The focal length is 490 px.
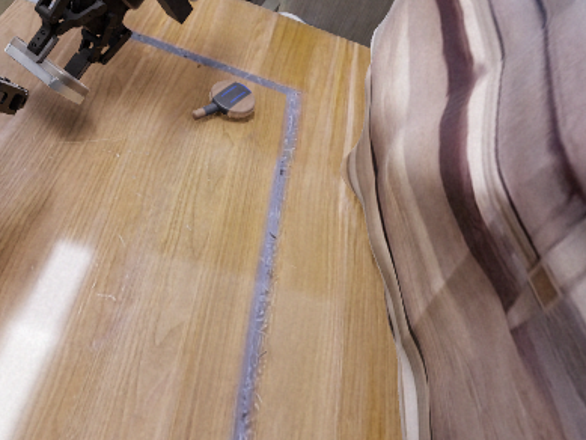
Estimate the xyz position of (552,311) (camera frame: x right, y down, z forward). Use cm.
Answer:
(17.0, 5.9, 33.2)

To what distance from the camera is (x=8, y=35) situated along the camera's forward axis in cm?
67.0

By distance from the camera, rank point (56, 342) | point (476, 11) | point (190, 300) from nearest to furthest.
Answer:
point (56, 342) → point (190, 300) → point (476, 11)

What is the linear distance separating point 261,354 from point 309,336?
2.53 inches

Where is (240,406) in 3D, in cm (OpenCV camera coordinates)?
(-5.5, 18.9, 50.2)

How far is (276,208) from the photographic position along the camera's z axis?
662 mm

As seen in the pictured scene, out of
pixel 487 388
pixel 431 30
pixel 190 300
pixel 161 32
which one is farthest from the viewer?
pixel 161 32

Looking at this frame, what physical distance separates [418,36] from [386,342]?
42.3 cm

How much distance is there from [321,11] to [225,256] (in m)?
1.967

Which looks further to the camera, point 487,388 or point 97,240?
point 97,240

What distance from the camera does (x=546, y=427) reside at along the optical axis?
1.137 ft

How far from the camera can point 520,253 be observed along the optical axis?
0.358m

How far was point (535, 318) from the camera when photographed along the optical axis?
0.353m

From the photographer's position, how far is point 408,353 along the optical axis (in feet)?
1.904

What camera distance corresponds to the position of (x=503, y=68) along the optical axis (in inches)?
19.97

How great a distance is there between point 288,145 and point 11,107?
0.406 metres

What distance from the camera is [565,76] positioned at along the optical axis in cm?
39.0

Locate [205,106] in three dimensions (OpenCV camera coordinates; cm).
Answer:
(-12.9, -16.8, 70.7)

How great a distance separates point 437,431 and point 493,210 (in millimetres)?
231

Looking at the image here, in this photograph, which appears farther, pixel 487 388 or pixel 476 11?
pixel 476 11

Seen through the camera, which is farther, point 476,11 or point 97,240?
point 476,11

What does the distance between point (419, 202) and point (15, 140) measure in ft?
1.584

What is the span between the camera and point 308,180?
71.3cm
